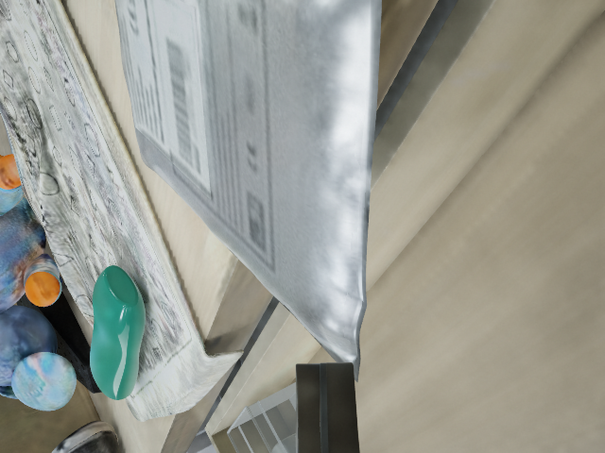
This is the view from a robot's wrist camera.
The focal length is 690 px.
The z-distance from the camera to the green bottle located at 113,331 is 45.7 cm.
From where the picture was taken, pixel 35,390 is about 73.5 cm away.
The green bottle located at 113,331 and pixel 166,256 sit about 10.1 cm from each other.
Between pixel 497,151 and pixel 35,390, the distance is 58.1 cm.
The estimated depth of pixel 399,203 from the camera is 36.1 cm.
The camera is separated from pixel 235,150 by 23.2 cm.
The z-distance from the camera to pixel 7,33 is 53.5 cm.
